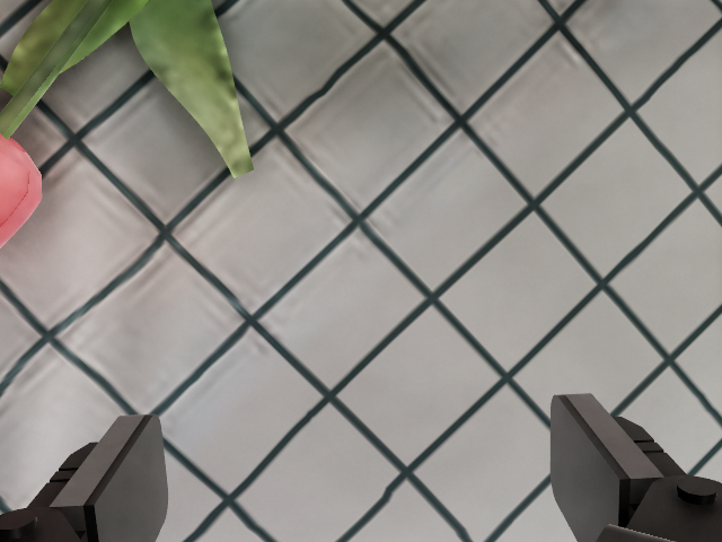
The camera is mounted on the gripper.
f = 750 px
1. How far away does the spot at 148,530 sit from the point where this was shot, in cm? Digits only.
13.4
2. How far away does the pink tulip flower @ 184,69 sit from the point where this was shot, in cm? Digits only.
22.9
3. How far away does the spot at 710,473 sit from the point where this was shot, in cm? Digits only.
27.2
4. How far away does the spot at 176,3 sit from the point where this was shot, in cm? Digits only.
22.7
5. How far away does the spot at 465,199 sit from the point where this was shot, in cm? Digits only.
24.9
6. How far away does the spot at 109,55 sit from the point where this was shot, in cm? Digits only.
22.7
